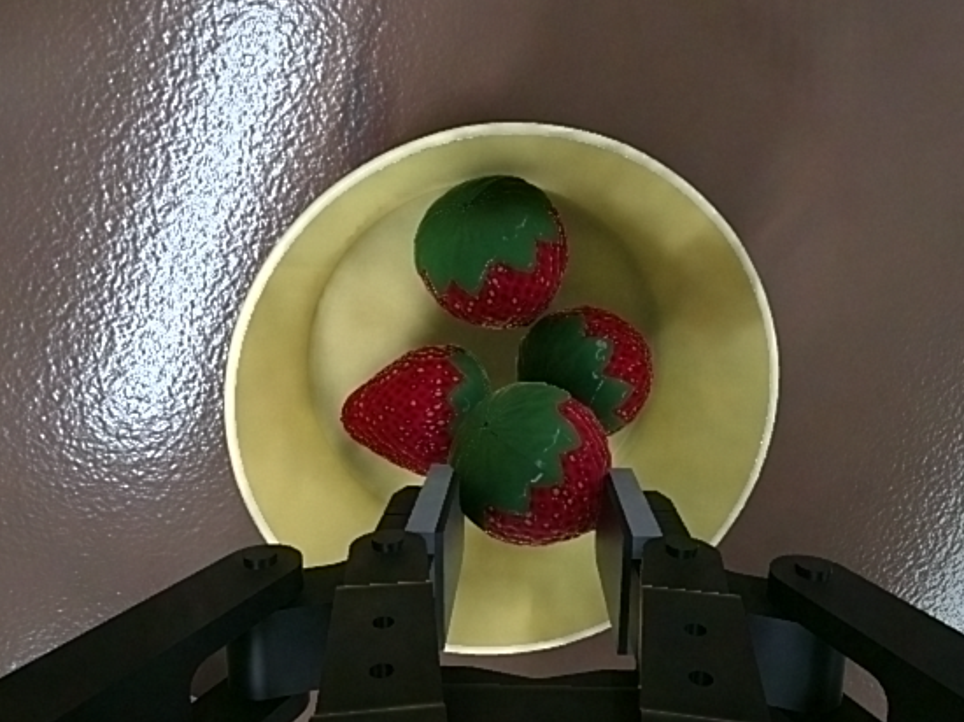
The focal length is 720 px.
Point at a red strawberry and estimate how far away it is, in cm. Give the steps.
Position in the image: (507, 449)
Edge pixels: (508, 543), (549, 385)
Size in the image = √((549 - 508)² + (543 - 385)²) = 163 px
Physical size ≈ 3.3 cm
Distance = focal length × physical size / size in the image = 720 × 3.3 / 163 = 14.6 cm
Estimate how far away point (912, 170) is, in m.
0.202
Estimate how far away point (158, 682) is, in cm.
8.4
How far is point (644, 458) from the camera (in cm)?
19.7
